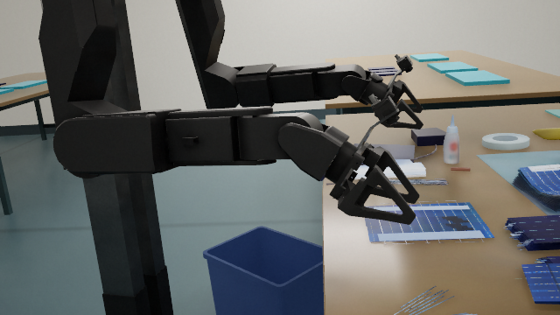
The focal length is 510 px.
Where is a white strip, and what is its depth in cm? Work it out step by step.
Location: (465, 234)
Endpoints: (378, 237), (482, 234)
Span in pixels = sqrt((482 - 378)^2 + (237 - 234)^2) = 104 px
Real span ≈ 18.0 cm
Distance from the camera = focal length * real span / span in pixels = 510 * 18.0 / 104 = 88.3 cm
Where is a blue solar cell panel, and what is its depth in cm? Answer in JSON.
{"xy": [419, 224], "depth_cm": 95.3}
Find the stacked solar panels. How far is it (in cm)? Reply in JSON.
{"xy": [551, 180], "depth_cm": 106.7}
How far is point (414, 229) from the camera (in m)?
0.932
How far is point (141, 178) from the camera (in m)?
1.112
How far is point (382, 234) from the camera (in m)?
0.918
